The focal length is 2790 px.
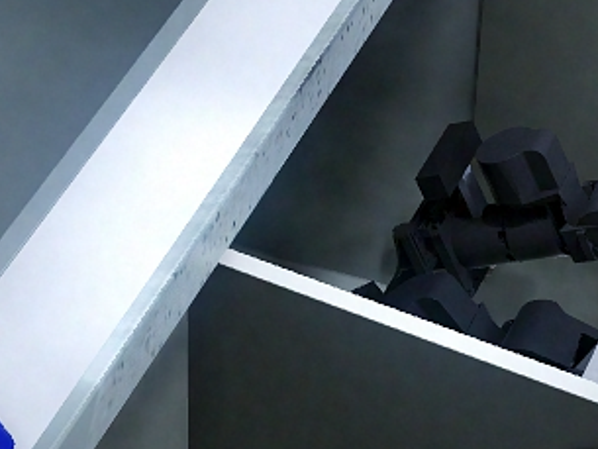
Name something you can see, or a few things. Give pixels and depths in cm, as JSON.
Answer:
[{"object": "grey sink basin", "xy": [0, 28], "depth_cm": 249.5}]

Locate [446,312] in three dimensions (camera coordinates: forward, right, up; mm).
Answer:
(2258, 118, -71)

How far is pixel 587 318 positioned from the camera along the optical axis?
2884 millimetres

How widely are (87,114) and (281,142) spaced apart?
0.368 metres

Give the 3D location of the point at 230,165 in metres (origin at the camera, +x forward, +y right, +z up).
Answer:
(2.010, -0.049, 0.042)

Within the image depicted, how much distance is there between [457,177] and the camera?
253.7cm

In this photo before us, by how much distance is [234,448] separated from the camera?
2.115m

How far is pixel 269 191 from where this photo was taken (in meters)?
2.967

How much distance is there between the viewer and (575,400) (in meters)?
1.912

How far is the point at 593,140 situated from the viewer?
9.012 ft

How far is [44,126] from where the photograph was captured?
2383mm

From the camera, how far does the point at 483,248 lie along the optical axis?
8.402 ft
